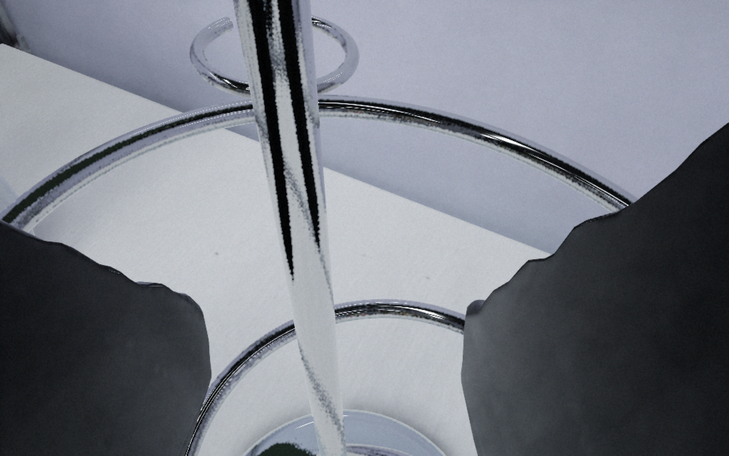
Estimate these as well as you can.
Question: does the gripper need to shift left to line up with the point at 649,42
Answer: No

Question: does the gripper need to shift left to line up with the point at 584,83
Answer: No

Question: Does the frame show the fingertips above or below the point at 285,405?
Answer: Above

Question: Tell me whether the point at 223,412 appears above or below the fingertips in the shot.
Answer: Below

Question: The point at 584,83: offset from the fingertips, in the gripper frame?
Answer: Right 14.8 cm, down 1.7 cm, forward 29.8 cm

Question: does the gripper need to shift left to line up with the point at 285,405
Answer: Yes

